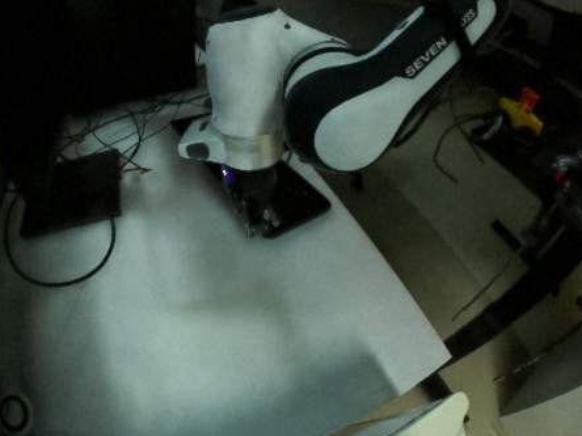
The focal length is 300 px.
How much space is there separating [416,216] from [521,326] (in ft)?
2.819

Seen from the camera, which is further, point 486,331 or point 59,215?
point 486,331

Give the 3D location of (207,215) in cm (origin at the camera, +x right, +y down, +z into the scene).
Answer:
(-15.4, -0.4, 53.9)

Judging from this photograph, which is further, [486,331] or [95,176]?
[486,331]

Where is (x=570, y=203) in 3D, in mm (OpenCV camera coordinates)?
(515, -6, 377)

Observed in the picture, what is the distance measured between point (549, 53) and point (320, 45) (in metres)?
0.755

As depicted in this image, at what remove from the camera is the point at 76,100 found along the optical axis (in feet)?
2.375

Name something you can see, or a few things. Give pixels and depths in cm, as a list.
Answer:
- monitor (36, 76): 27.2 cm
- yellow emergency stop box (513, 119): 46.4 cm

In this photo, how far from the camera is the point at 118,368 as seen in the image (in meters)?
0.329

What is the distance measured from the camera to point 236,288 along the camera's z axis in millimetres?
445

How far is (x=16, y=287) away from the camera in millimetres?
363

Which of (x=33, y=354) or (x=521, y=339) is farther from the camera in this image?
(x=521, y=339)

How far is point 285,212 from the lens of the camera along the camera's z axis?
0.528 meters

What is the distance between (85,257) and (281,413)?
411 mm

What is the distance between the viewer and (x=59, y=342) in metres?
0.328

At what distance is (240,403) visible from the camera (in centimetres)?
33.0

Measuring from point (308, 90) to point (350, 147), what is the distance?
0.053 m

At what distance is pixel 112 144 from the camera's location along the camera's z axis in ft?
2.191
